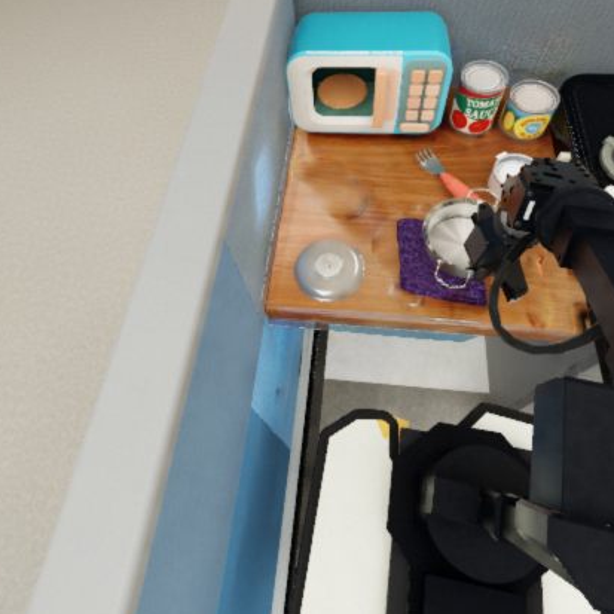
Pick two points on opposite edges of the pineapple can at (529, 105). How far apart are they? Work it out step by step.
Physical span ≈ 8.8 cm
Opposite edges: (513, 138), (541, 82)
Span in pixels = √((541 - 513)² + (138 - 82)²) = 63 px
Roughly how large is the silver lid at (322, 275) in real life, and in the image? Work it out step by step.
Physical span ≈ 8.8 cm
Opposite edges: (306, 292), (352, 246)
Span in pixels = √((352 - 306)² + (292 - 246)²) = 65 px
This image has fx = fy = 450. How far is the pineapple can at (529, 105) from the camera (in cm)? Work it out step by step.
Depth = focal length × physical span / span in pixels = 450 × 8.8 / 63 = 62.9 cm
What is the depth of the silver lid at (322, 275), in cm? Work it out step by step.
Depth = focal length × physical span / span in pixels = 450 × 8.8 / 65 = 60.9 cm
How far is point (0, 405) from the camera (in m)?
1.288
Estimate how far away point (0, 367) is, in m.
1.344
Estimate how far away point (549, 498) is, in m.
0.139
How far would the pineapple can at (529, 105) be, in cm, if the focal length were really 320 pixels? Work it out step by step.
Depth = focal length × physical span / span in pixels = 320 × 8.8 / 63 = 44.7 cm
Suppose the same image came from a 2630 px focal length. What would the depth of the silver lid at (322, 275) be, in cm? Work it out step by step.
Depth = focal length × physical span / span in pixels = 2630 × 8.8 / 65 = 356.1 cm
